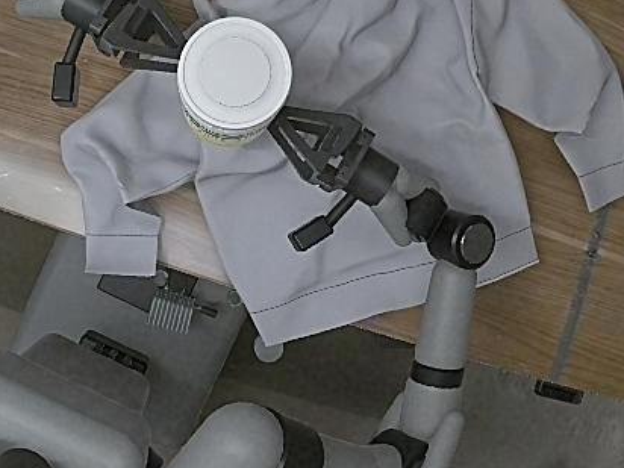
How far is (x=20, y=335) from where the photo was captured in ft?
5.435

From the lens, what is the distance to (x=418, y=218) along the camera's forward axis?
2.749 ft

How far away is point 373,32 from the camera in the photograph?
1007 millimetres

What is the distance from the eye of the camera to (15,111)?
38.74 inches

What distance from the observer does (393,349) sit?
196.2 centimetres

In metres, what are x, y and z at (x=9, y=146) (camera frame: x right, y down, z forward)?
(-0.414, -0.117, 0.985)

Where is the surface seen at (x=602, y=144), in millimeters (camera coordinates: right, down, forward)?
(433, -130, 1078)

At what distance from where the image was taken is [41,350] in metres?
0.903

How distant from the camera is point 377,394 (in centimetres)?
196.2

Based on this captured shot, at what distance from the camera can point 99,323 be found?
1.675 m

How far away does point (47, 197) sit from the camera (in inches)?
39.17

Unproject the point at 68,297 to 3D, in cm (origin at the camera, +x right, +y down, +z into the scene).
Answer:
(-54.9, 14.7, 166.4)
